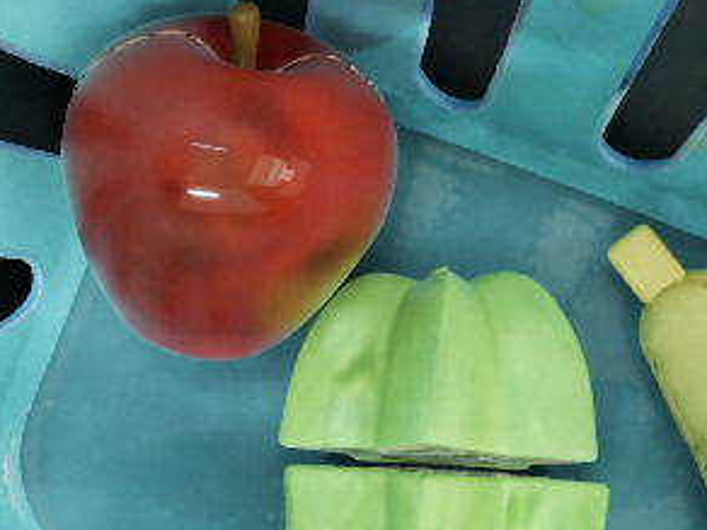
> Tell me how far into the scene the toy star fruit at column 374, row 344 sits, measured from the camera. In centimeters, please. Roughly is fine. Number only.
19
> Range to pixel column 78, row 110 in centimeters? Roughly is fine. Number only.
17
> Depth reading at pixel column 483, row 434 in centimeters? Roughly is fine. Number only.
18
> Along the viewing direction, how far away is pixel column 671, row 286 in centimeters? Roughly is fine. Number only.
19
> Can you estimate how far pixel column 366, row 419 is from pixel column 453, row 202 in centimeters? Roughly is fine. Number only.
5
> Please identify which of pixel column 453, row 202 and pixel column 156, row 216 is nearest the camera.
pixel column 156, row 216
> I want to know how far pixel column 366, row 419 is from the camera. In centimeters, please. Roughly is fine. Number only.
18
